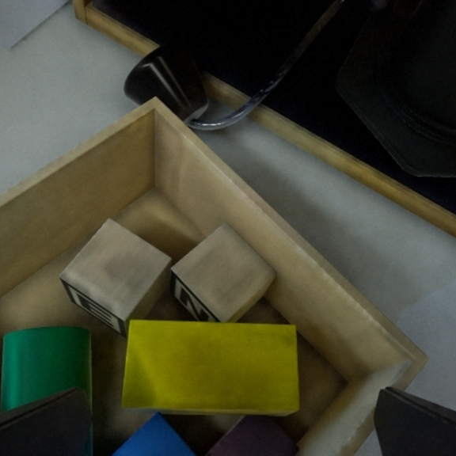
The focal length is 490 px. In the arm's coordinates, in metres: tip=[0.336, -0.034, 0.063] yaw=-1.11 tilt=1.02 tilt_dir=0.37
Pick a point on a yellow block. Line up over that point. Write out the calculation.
Yellow block: at (191, 350)
Going straight down, the gripper lands at: (202, 422)
Error right in the picture ≈ -0.007 m
Error up in the picture ≈ 0.021 m
Picture right, in the arm's axes = (cos(yaw), sin(yaw)) = (cos(-1.11), sin(-1.11)) = (0.445, -0.896)
Picture up, in the arm's axes = (-sin(yaw), cos(yaw)) = (0.896, 0.445)
Move = error right * picture right + error up * picture up = -0.007 * (0.445, -0.896) + 0.021 * (0.896, 0.445) = (0.016, 0.016) m
New position = tip + move = (0.336, -0.034) + (0.016, 0.016) = (0.352, -0.018) m
Length of the move = sqrt(0.016^2 + 0.016^2) = 0.023 m
Lined up already (within 0.02 m)? 0.023 >= 0.02, so no
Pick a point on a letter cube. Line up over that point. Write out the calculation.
Letter cube: at (122, 292)
Going straight down, the gripper lands at: (202, 422)
Error right in the picture ≈ -0.032 m
Error up in the picture ≈ 0.041 m
Picture right, in the arm's axes = (cos(yaw), sin(yaw)) = (cos(-1.11), sin(-1.11)) = (0.445, -0.896)
Picture up, in the arm's axes = (-sin(yaw), cos(yaw)) = (0.896, 0.445)
Move = error right * picture right + error up * picture up = -0.032 * (0.445, -0.896) + 0.041 * (0.896, 0.445) = (0.022, 0.047) m
New position = tip + move = (0.336, -0.034) + (0.022, 0.047) = (0.358, 0.013) m
Length of the move = sqrt(0.022^2 + 0.047^2) = 0.052 m
Lined up already (within 0.02 m)? 0.052 >= 0.02, so no
